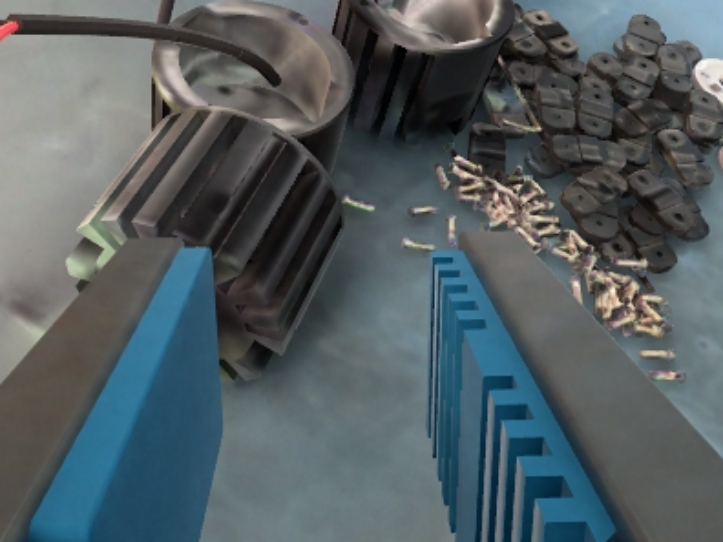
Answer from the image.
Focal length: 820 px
As for point x=181, y=380 and point x=251, y=382, the farther away is point x=251, y=382.
The difference in camera distance, point x=607, y=139 minus point x=77, y=236, is 55 mm.
Looking at point x=694, y=19 and point x=340, y=292, the one further back is point x=694, y=19.
Going straight from point x=340, y=292 to point x=77, y=236 covers 69 mm.
The depth of point x=709, y=92 is 292 mm.
Taking depth into account, point x=607, y=139 and point x=694, y=19 are 99 mm apart.
The 3D distance between point x=181, y=380 and point x=251, y=382 comes to 131 mm.
